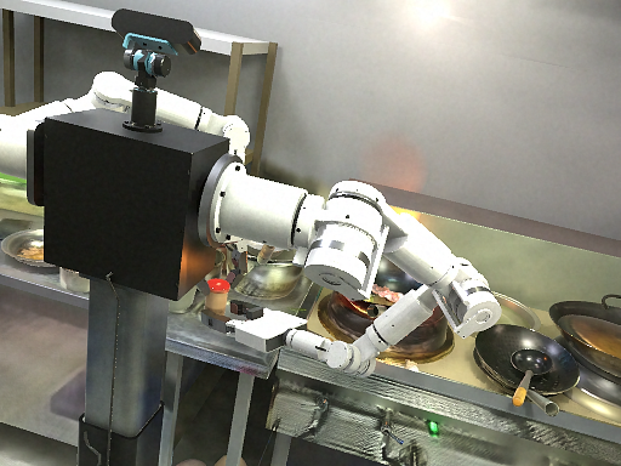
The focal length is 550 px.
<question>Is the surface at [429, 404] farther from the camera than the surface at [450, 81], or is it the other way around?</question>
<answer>the surface at [450, 81]</answer>
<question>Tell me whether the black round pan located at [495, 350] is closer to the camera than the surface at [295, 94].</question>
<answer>yes</answer>
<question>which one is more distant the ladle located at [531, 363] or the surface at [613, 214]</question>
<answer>the surface at [613, 214]</answer>
